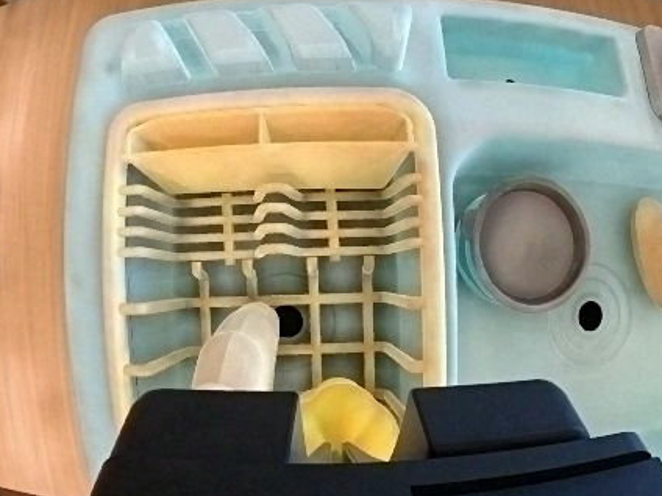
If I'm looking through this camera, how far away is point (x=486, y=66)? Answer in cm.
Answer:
Roughly 21.0 centimeters from the viewpoint.
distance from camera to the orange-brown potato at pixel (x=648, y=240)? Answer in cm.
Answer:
I'd estimate 20.4 centimeters.
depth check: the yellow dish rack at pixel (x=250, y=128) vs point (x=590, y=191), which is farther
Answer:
Probably point (x=590, y=191).
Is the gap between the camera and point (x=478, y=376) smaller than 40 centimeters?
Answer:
yes
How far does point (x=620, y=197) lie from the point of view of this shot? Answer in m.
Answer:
0.229 meters.
